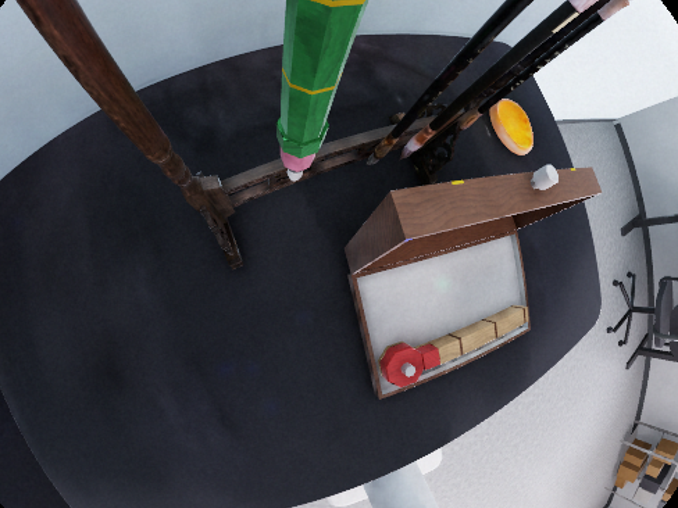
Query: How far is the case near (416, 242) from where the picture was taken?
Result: The range from the camera to the case near (416, 242) is 33.0 centimeters.
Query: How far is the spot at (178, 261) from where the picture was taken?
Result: The range from the camera to the spot at (178, 261) is 29.5 centimeters.
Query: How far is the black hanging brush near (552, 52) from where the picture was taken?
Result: The range from the camera to the black hanging brush near (552, 52) is 11.8 centimeters.
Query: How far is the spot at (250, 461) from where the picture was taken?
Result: The range from the camera to the spot at (250, 461) is 29.6 centimeters.
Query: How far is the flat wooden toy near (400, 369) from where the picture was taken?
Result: The range from the camera to the flat wooden toy near (400, 369) is 30.6 centimeters.
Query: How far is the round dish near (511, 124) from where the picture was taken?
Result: The range from the camera to the round dish near (511, 124) is 39.6 centimeters.
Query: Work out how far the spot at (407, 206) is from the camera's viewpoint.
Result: In camera coordinates, the spot at (407, 206) has a depth of 16.6 centimeters.
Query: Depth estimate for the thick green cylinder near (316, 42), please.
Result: Relative to the camera, the thick green cylinder near (316, 42) sits at a depth of 6.2 centimeters.
